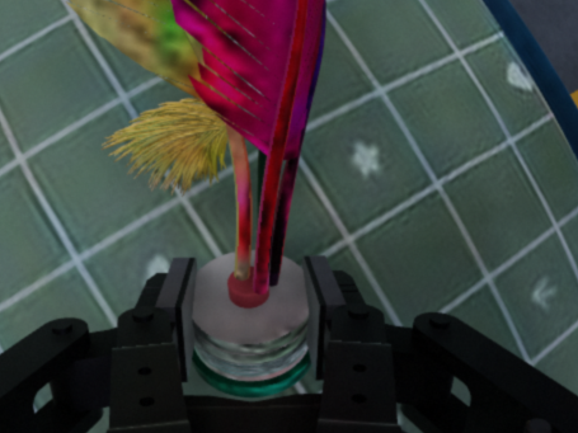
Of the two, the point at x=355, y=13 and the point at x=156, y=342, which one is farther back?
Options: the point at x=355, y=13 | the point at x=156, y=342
the point at x=355, y=13
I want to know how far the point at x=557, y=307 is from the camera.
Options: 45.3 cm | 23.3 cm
23.3 cm
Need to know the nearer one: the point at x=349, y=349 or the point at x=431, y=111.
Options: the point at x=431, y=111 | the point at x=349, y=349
the point at x=349, y=349
